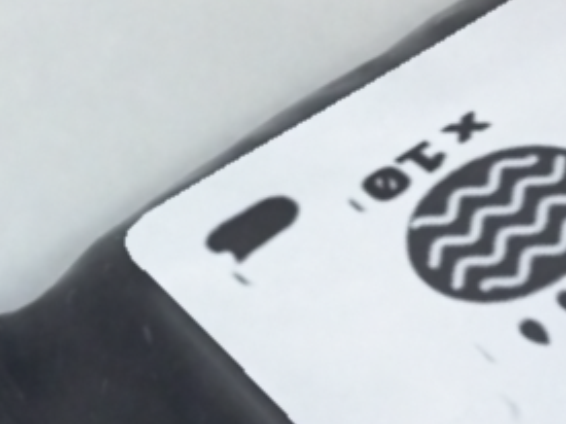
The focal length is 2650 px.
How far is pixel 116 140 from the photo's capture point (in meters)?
0.343

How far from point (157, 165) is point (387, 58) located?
43 mm

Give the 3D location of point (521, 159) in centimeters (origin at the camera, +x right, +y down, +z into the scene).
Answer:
(2.6, -0.6, 28.6)

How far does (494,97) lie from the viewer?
0.965ft

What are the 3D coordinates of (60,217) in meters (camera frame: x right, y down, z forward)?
(-0.028, 0.001, 0.335)

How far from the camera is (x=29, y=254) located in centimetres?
33.1

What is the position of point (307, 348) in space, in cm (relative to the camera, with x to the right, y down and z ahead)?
(0.3, 1.4, 27.5)

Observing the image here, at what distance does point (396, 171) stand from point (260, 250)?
18mm

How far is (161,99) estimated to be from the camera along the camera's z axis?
1.137ft

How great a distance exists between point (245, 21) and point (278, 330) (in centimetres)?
8.7

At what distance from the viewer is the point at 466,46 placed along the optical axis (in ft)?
0.993

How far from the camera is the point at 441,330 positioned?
274mm

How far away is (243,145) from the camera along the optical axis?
30.0 centimetres

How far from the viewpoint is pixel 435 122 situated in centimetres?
29.3

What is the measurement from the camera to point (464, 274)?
278 mm
